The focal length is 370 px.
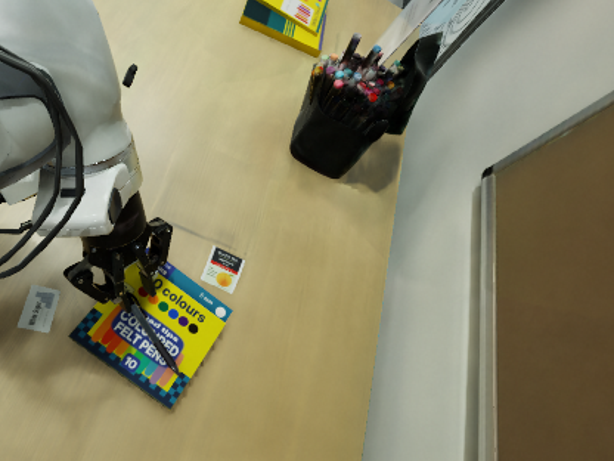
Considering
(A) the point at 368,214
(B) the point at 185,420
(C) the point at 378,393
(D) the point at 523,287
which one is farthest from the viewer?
(A) the point at 368,214

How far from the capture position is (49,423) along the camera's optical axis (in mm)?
370

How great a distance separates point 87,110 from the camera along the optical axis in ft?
0.888

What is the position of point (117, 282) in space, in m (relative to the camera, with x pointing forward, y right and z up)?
(0.398, -0.229, -0.063)

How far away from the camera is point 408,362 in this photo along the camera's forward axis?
2.089ft

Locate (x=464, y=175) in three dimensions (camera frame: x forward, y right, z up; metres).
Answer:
(0.759, 0.264, 0.094)

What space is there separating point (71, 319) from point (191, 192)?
26.9 centimetres

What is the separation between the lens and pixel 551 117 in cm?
64.9

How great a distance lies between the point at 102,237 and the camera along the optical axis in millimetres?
344

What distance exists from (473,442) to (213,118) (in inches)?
24.78

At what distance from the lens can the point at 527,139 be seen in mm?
667

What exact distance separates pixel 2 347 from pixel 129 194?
0.269 meters

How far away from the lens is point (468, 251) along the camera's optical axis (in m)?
0.650

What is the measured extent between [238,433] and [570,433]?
0.358 meters

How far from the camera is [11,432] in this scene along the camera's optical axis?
34.7 cm

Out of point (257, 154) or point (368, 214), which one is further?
point (368, 214)

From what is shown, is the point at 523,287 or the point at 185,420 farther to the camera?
the point at 523,287

